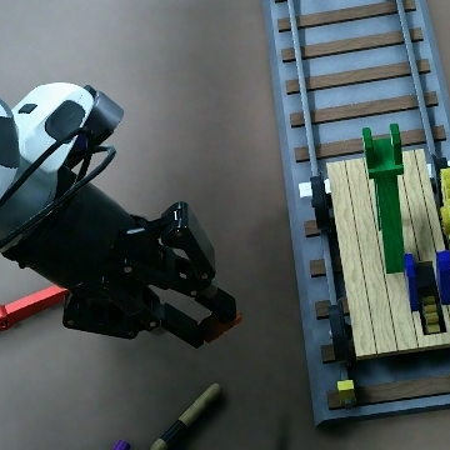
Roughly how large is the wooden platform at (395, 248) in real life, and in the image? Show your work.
Physical span ≈ 16.6 cm
Endpoints: (378, 138), (411, 352)
Apparent span = √((411 − 378)² + (352 − 138)²) = 217 px
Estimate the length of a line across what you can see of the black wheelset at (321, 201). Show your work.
Physical span ≈ 5.0 cm
Endpoints: (320, 170), (323, 228)
Apparent span = √((323 − 320)² + (228 − 170)²) = 58 px
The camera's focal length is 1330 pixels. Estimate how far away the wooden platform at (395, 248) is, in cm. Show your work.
Depth = focal length × physical span ÷ apparent span = 1330 × 16.6 ÷ 217 = 101.7 cm
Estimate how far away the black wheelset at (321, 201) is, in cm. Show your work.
Depth = focal length × physical span ÷ apparent span = 1330 × 5.0 ÷ 58 = 114.7 cm
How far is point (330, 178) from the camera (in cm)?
114.0
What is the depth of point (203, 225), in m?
1.208
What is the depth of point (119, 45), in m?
1.375
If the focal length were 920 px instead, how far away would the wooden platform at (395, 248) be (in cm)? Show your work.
Depth = focal length × physical span ÷ apparent span = 920 × 16.6 ÷ 217 = 70.4 cm
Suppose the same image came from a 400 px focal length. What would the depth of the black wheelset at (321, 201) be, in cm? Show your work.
Depth = focal length × physical span ÷ apparent span = 400 × 5.0 ÷ 58 = 34.5 cm
